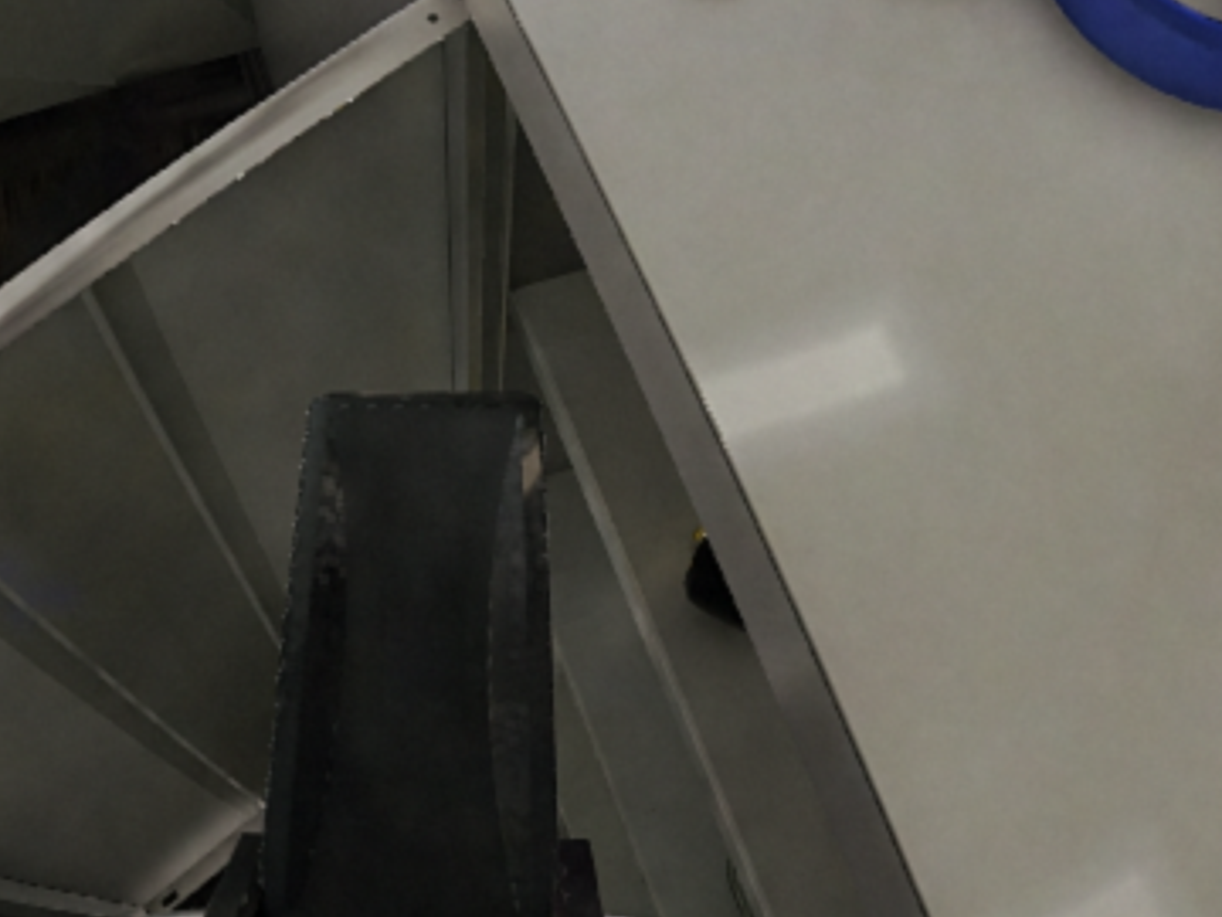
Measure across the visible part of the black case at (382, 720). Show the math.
Real size ≈ 4.6 cm
Endpoints: (275, 720), (553, 720)
Apparent size = 553 - 275 = 278 px
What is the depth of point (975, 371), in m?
0.309
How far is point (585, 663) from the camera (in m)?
0.899
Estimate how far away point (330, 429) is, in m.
0.240
